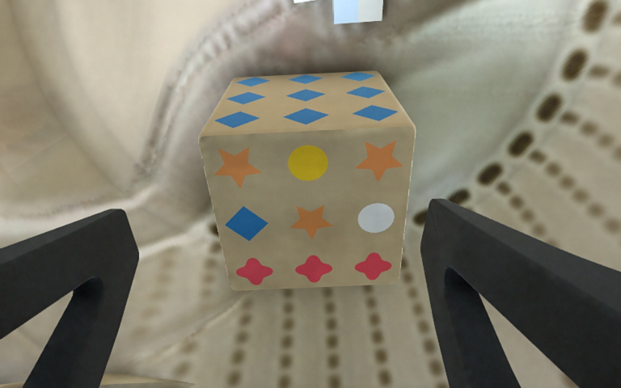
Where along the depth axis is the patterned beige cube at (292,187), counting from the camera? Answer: 10.1 cm.
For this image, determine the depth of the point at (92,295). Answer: 7.2 cm.
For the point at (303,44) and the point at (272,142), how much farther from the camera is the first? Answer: 4.1 cm.
